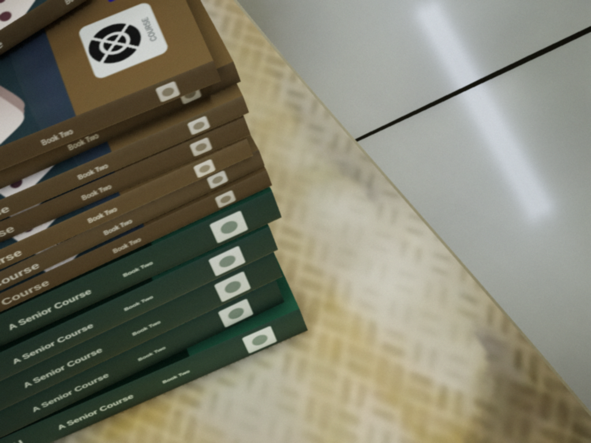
1. camera to the brown schoolbook seen at [46, 231] distance pls
Roughly is fine. Reply in plain English.
The distance between the lens and the brown schoolbook seen at [46, 231] is 58 centimetres.
2. camera to the point at [330, 326] distance pls
Roughly is fine. Reply in plain English.
The distance between the lens and the point at [330, 326] is 68 centimetres.
3. camera to the point at [190, 253] distance pls
Roughly is fine. Reply in plain English.
The distance between the lens and the point at [190, 253] is 62 centimetres.
4. camera to the point at [533, 376] distance pls
Roughly is fine. Reply in plain English.
The distance between the lens and the point at [533, 376] is 65 centimetres.
5. camera to the point at [321, 241] distance pls
Roughly is fine. Reply in plain English.
The distance between the lens and the point at [321, 241] is 71 centimetres.
